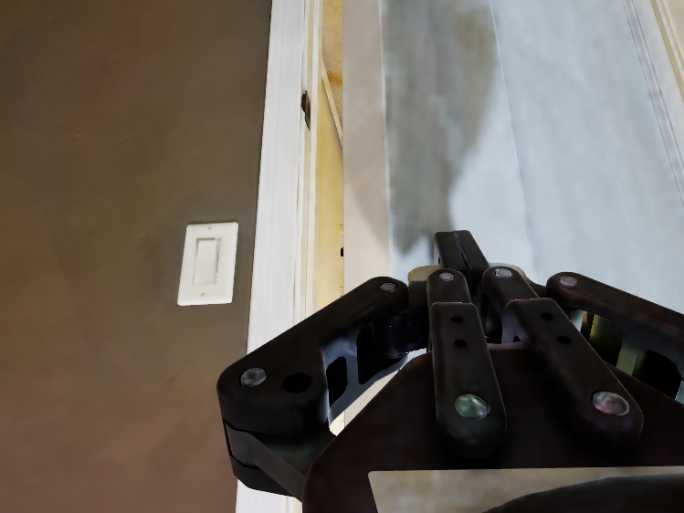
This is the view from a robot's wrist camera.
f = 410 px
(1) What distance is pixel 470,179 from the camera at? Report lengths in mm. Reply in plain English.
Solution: About 213 mm.
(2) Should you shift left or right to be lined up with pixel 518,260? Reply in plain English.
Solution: Right, judging by the image.
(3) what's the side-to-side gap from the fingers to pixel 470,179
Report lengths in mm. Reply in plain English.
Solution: 17 mm right, roughly.
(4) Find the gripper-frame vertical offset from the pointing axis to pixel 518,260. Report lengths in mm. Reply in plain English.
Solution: I'd say 25 mm down.
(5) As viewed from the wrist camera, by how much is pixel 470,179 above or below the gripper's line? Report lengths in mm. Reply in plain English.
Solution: Around 16 mm up, I think.
